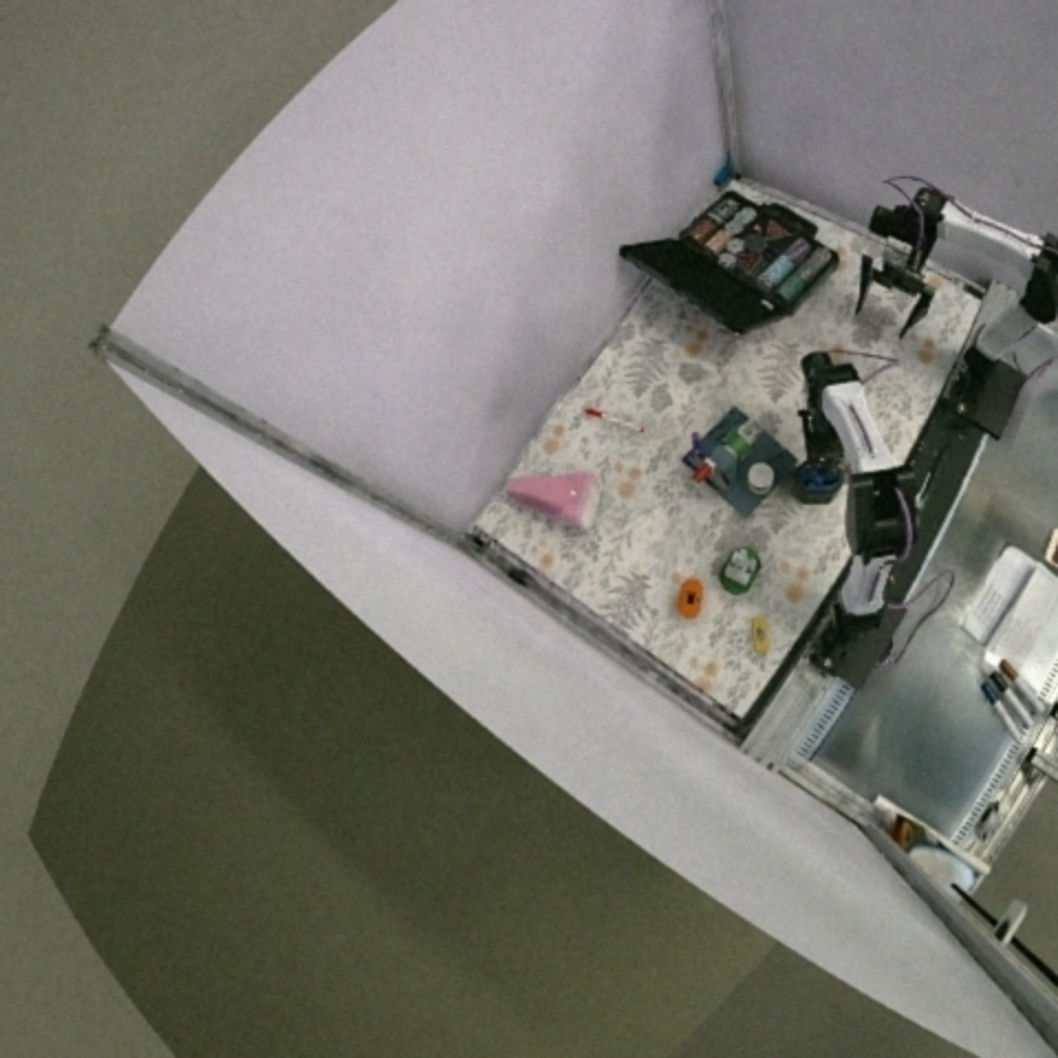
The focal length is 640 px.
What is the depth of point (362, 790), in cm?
213.7
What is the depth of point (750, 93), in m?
1.185
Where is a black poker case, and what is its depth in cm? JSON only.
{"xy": [728, 287], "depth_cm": 129.4}
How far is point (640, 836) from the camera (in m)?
0.306
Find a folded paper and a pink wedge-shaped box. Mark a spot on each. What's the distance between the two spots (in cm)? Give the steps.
Folded paper: pixel (1019, 583), depth ≈ 102.6 cm
Pink wedge-shaped box: pixel (538, 492), depth ≈ 131.7 cm
Difference in the image plane ≈ 98.2 cm
Depth difference = 131.7 − 102.6 = 29.1 cm
Distance = √(difference in the image plane² + depth difference²) = √(98.2² + 29.1²) = 102.4 cm
